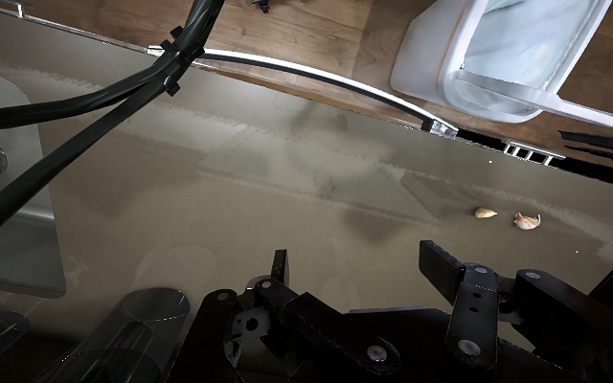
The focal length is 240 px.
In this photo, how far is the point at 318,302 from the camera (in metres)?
0.088

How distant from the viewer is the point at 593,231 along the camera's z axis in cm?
41.4

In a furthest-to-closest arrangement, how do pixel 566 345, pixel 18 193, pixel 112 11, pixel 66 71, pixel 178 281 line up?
pixel 112 11
pixel 178 281
pixel 66 71
pixel 566 345
pixel 18 193

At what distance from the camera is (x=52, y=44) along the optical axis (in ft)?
0.989

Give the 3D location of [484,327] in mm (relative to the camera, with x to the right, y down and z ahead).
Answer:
(54, 41, 72)

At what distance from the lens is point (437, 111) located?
47.46 inches

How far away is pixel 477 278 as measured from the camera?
0.343 feet

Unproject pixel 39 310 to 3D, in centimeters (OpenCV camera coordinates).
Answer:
(-54.3, 24.3, 48.6)

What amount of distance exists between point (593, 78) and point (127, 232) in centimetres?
193.9

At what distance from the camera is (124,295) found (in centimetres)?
47.0

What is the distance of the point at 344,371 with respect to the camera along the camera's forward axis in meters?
0.067

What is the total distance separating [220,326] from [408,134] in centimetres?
34.4

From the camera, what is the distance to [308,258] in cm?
43.5

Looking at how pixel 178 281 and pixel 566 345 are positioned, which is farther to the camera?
pixel 178 281

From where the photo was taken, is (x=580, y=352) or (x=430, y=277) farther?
(x=430, y=277)

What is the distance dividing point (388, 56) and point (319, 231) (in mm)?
1047

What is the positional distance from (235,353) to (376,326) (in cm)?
5.8
